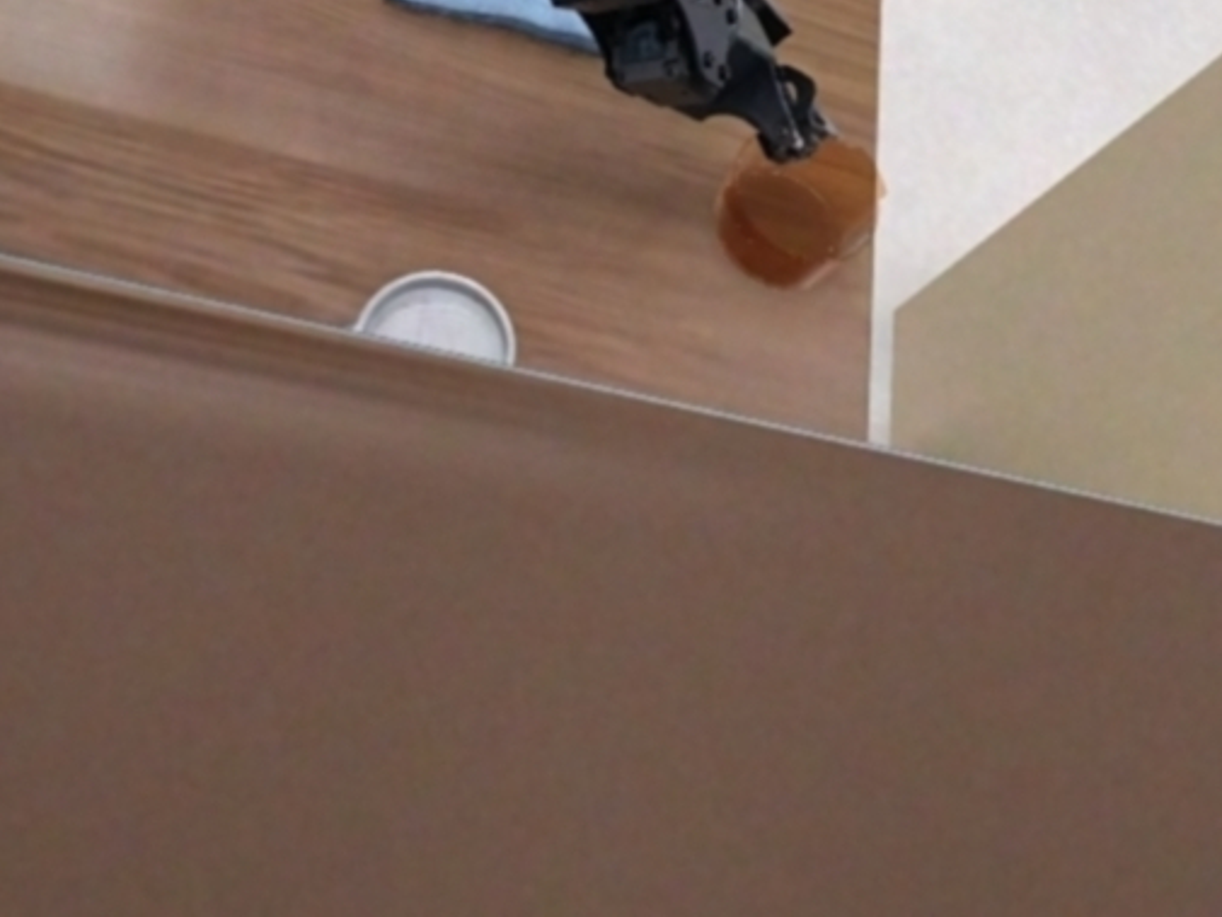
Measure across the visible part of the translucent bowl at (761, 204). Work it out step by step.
Real size ~ 8.4 cm
Edges: (724, 181), (870, 240)
Apparent size = sqrt((870 - 724)**2 + (240 - 181)**2) = 157 px
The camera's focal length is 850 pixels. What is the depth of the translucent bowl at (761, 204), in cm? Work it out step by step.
Distance = focal length * real size / apparent size = 850 * 8.4 / 157 = 45.5 cm
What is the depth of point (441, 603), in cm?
27.8
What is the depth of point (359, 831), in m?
0.254
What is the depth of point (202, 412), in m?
0.277
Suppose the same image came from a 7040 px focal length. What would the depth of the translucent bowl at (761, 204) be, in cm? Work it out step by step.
Distance = focal length * real size / apparent size = 7040 * 8.4 / 157 = 376.7 cm
